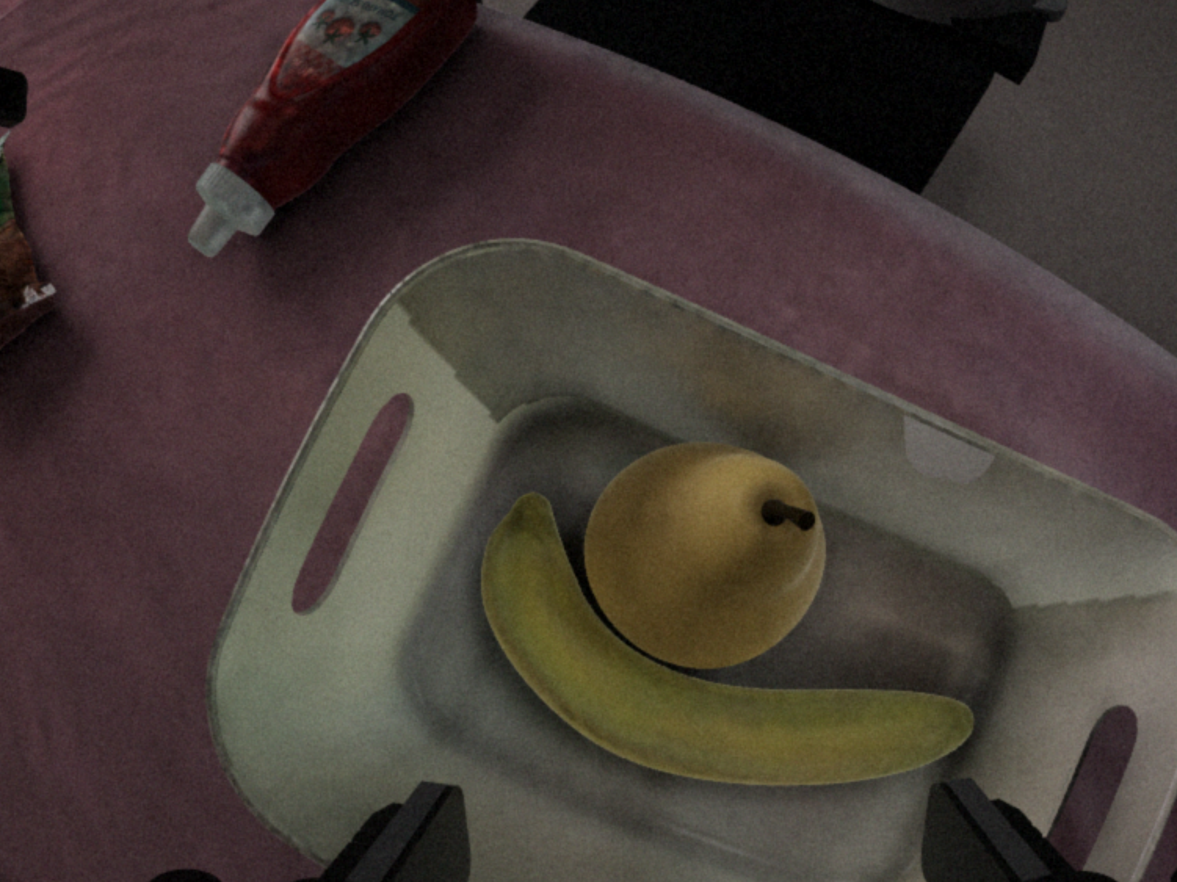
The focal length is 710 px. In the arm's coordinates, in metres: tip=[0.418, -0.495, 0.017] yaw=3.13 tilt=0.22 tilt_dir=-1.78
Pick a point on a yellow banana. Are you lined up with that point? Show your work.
Yellow banana: at (663, 722)
Going straight down, the gripper lands at: (679, 729)
Offset right in the picture ≈ -0.004 m
Offset up in the picture ≈ 0.002 m
Picture right, in the arm's axes = (cos(yaw), sin(yaw)) = (cos(3.13), sin(3.13)) = (-1.000, 0.012)
Picture up, in the arm's axes = (-sin(yaw), cos(yaw)) = (-0.012, -1.000)
Move = offset right × picture right + offset up × picture up = -0.004 × (-1.000, 0.012) + 0.002 × (-0.012, -1.000) = (0.004, -0.002) m
Goal = tip + move = (0.418, -0.495) + (0.004, -0.002) = (0.422, -0.497) m
Length of the move = √(0.004² + (-0.002)²) = 0.004 m
Lined up (within 0.02 m)? 0.004 < 0.02, so yes
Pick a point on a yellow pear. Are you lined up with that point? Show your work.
Yellow pear: at (691, 569)
Going straight down, the gripper lands at: (679, 729)
Offset right in the picture ≈ 0.001 m
Offset up in the picture ≈ 0.050 m
Picture right, in the arm's axes = (cos(yaw), sin(yaw)) = (cos(3.13), sin(3.13)) = (-1.000, 0.012)
Picture up, in the arm's axes = (-sin(yaw), cos(yaw)) = (-0.012, -1.000)
Move = offset right × picture right + offset up × picture up = 0.001 × (-1.000, 0.012) + 0.050 × (-0.012, -1.000) = (-0.002, -0.050) m
Goal = tip + move = (0.418, -0.495) + (-0.002, -0.050) = (0.416, -0.545) m
Length of the move = √((-0.002)² + (-0.050)²) = 0.050 m
Lined up (within 0.02 m)? 0.050 ≥ 0.02, so no
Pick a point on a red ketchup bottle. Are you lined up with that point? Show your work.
Red ketchup bottle: at (392, 7)
Going straight down, the gripper lands at: (679, 729)
Offset right in the picture ≈ -0.131 m
Offset up in the picture ≈ 0.290 m
Picture right, in the arm's axes = (cos(yaw), sin(yaw)) = (cos(3.13), sin(3.13)) = (-1.000, 0.012)
Picture up, in the arm's axes = (-sin(yaw), cos(yaw)) = (-0.012, -1.000)
Move = offset right × picture right + offset up × picture up = -0.131 × (-1.000, 0.012) + 0.290 × (-0.012, -1.000) = (0.128, -0.292) m
Goal = tip + move = (0.418, -0.495) + (0.128, -0.292) = (0.546, -0.787) m
Length of the move = √(0.128² + (-0.292)²) = 0.319 m
Lined up (within 0.02 m)? 0.319 ≥ 0.02, so no
